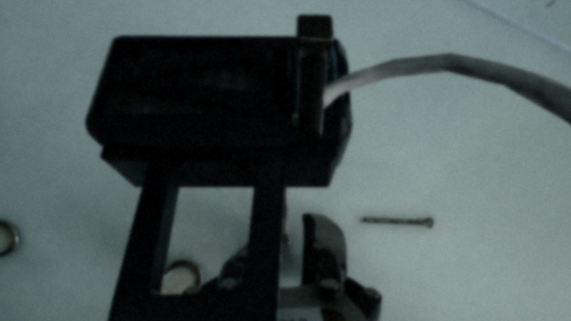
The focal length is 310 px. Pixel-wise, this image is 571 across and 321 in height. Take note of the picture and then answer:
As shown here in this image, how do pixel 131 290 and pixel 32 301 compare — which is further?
pixel 32 301

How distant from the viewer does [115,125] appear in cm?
7.7

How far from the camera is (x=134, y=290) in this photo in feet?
0.201

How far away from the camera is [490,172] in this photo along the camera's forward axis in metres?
0.219

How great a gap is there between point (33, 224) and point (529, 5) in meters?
0.383

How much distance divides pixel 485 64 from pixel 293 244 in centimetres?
19.5

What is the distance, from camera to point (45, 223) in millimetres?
225

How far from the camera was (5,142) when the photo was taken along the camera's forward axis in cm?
22.8

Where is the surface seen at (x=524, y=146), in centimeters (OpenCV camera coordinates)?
(17.3, -0.9, 22.0)

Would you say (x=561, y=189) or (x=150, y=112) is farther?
(x=561, y=189)

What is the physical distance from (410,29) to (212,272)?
0.224 m

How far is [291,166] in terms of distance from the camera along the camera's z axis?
3.23 inches

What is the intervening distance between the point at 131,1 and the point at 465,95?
245 mm

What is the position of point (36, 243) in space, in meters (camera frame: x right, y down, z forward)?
(-0.178, 0.061, 0.225)

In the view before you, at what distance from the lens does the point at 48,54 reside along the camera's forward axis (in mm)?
229

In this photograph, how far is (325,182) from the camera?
0.091 meters
